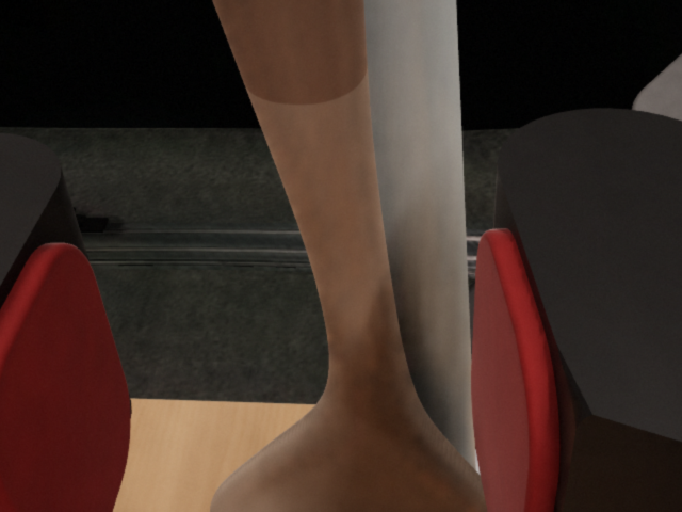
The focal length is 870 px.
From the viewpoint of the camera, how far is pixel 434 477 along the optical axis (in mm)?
168

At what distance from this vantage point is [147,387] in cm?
120.5

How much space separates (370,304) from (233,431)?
300 mm

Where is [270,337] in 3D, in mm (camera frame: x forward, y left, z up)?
(1240, 101, -116)

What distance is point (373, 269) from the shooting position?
13.0 cm

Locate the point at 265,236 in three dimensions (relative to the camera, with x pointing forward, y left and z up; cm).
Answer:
(135.3, 11.6, 3.1)

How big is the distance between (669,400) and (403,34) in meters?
0.067

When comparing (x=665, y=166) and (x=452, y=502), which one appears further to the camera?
(x=452, y=502)

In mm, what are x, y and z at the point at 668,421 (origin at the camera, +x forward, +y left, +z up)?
(64, -24, -12)

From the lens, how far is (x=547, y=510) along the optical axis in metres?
0.075

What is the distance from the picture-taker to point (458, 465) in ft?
0.547

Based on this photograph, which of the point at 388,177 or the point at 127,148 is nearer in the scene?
the point at 388,177

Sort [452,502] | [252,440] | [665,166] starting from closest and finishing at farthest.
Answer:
[665,166], [452,502], [252,440]

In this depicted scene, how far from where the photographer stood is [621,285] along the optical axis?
0.249 feet

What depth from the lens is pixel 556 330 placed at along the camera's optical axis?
72 millimetres

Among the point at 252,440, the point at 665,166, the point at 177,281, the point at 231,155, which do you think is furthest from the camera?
the point at 231,155

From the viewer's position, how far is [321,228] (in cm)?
12.0

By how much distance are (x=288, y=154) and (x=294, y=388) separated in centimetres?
108.6

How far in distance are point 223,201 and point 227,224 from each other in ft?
0.269

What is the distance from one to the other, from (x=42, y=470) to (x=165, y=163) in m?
1.487

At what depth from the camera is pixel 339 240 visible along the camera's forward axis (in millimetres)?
121

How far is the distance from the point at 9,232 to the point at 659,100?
10.29 inches

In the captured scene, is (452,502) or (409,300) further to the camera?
(452,502)
